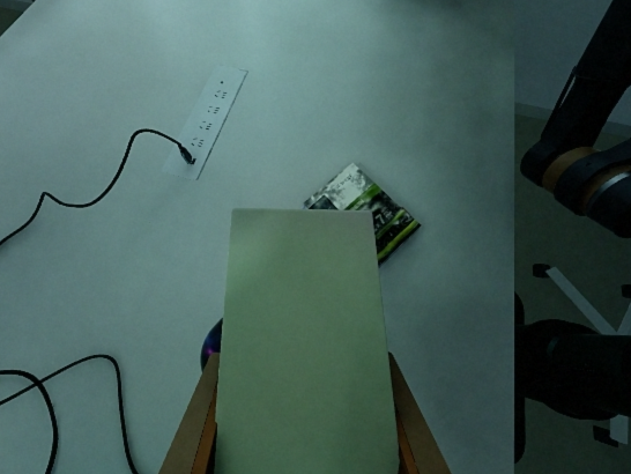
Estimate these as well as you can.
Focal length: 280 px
* **pixel column 338, row 446 range from camera (cm):** 6.8
* **pixel column 45, row 37 range from camera (cm):** 56.6
* **pixel column 343, row 290 range from camera (cm):** 7.9
* **pixel column 551, row 350 range from camera (cm):** 47.6
* **pixel column 68, row 238 range from camera (cm):** 43.8
* **pixel column 110, row 81 range from camera (cm):** 54.1
* **pixel column 261, row 442 z distance from camera (cm):** 6.8
* **dist pixel column 343, row 290 to pixel column 338, row 446 (cm):** 3.5
